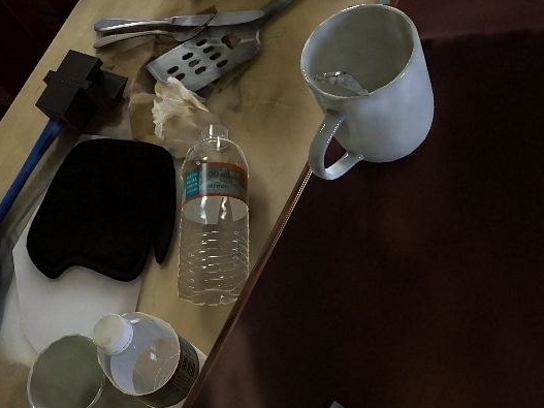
### In three-dimensional space, how far apart are the black cloth at (88,213) and the mug at (380,63) (cm)? Reply in plain English.
Close to 41.8 cm.

### In three-dimensional space, how far apart are the table knife at (106,27) and the clear plastic bottle at (208,200) (cm)? Reply in plain English.
Close to 37.4 cm.

### How much jaw opening does the clear plastic bottle at (208,200) require (cm)? Reply in plain English.
6.8 cm, roughly.

### From this vantage point, how far off is the table knife at (106,27) (cm)? Reply in plain English.
It's 103.7 cm away.

### closer to camera: the black cloth or the mug at (380,63)? Reply in plain English.
The mug, by the look of it.

